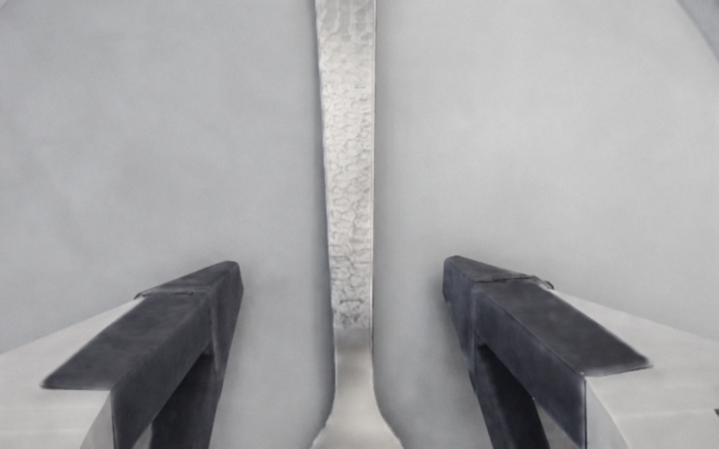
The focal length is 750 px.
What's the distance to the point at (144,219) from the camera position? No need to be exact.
Around 17 centimetres
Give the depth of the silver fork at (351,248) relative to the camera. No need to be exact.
Around 16 centimetres
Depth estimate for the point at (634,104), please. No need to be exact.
Around 18 centimetres
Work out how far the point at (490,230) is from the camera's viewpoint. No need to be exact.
Around 17 centimetres
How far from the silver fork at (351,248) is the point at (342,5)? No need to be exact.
Around 6 centimetres
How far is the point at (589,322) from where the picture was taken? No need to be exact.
Around 11 centimetres
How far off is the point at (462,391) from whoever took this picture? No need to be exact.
Around 16 centimetres
